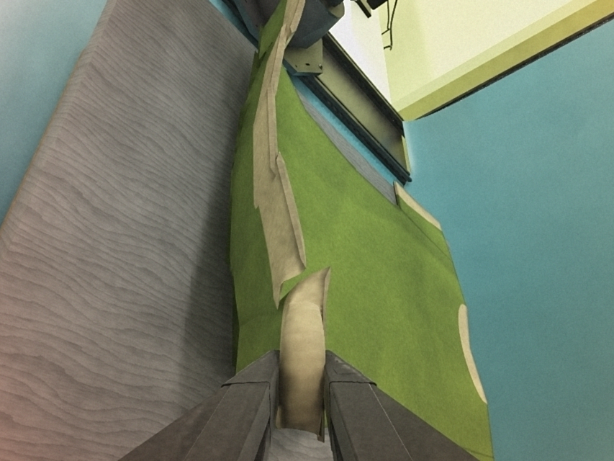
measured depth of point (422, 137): 39.2 inches
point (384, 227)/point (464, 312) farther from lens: Point (464, 312)
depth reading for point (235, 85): 14.9 inches
